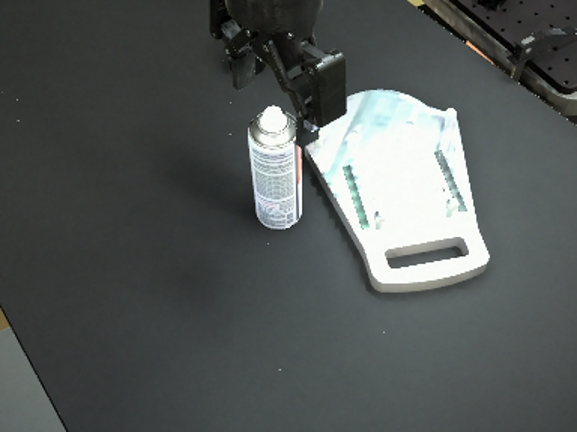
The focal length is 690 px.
[request] What's the depth to the spot at (355, 87)?
A) 91 centimetres
B) 181 centimetres
[reply] A
[request] The mounting plate @ (359, 164) to the spot at (490, 275), how far?
A) 19 centimetres
B) 10 centimetres
[reply] A
[request] Depth of the mounting plate @ (359, 164) from the viewer?
A) 80 centimetres
B) 37 centimetres
C) 17 centimetres
D) 173 centimetres
[reply] A
